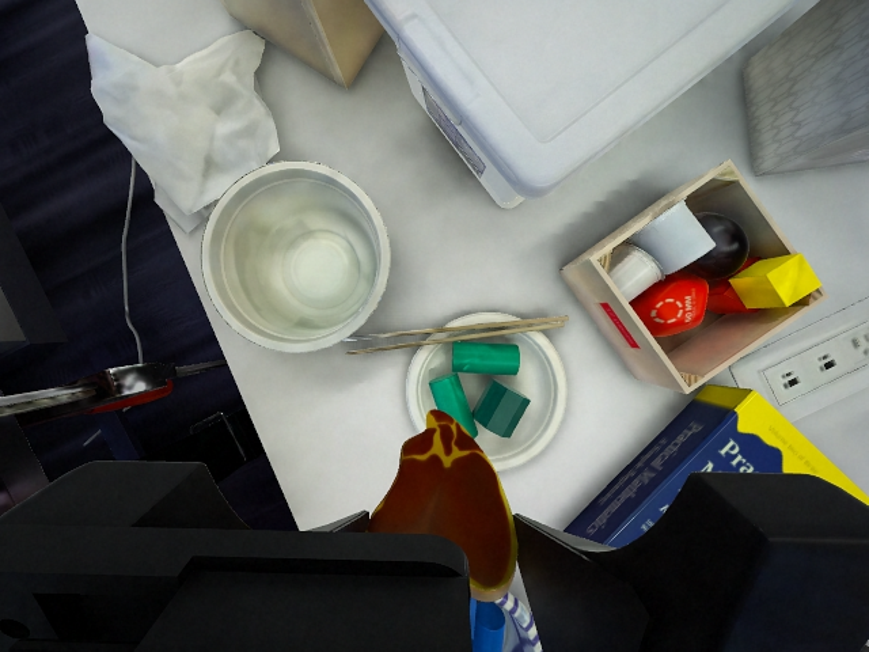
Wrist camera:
Prompt: what's the side-to-side gap from the fingers to the plastic bin at (501, 185)
Response: Best guess: 1.9 in right.

Prompt: Determine whether the wooden box at (686, 351) is positioned to the right of the gripper in the frame. (yes/no)
Response: yes

Prompt: The gripper needs to line up with the crumpled tissue at (227, 135); what side-to-side move does that take?
Response: Close to 7.7 in left.

Prompt: How far to the left or right of where the gripper is pointing is the yellow block at (782, 277)?
Response: Looks like 9.9 in right.

Prompt: What translation of the gripper, in its own frame, lands the fingertips on the white cylinder at (674, 226)?
Response: Shift 6.9 in right, 5.1 in up and 5.4 in forward.

Prompt: Would the hand remain short of the wooden box at (686, 351) following a 13 in forward move along its axis? (yes/no)
Response: no

Prompt: how far ahead along the gripper direction is the plastic bin at (501, 185)
Response: 6.3 in in the pointing direction.

Prompt: Robot, how far forward along the tool axis is the crumpled tissue at (227, 135) from your fingertips?
Response: That'd be 8.0 in.

